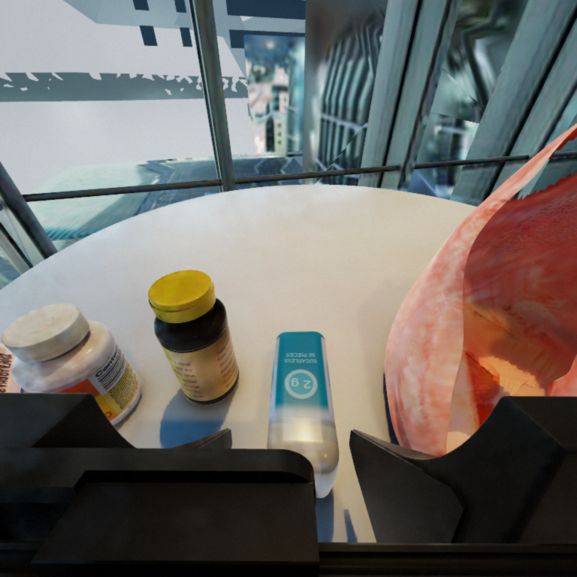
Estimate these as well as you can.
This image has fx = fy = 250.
Checking: how far is point (111, 262) from my camera right now?

Approx. 39.9 cm.

Along the viewing direction, how far away is point (551, 333)?

Approx. 27.0 cm.

Which is closer: point (227, 158), point (550, 242)?

Point (550, 242).

What is the depth value of point (436, 77)?

Approx. 117.1 cm.

Which is nearest the camera out of point (436, 54) and point (378, 345)?

Point (378, 345).

Estimate the true distance between point (111, 262) and point (378, 345).

Approx. 40.8 cm.

